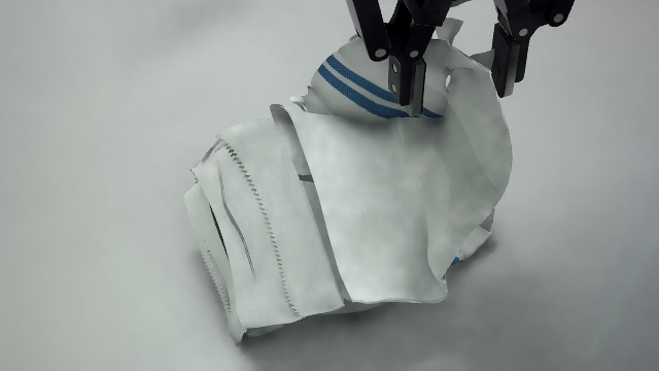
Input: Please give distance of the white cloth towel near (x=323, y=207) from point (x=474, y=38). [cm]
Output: About 26.9 cm, straight-line.
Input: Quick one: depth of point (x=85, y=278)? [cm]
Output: Depth: 89.9 cm.
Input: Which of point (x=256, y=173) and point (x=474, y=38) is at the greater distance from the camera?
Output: That would be point (x=474, y=38).
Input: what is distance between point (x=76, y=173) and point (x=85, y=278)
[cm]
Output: Close to 9.1 cm.
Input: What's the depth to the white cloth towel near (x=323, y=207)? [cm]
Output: 85.2 cm from the camera.
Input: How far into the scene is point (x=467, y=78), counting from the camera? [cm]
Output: It's roughly 79.9 cm from the lens.
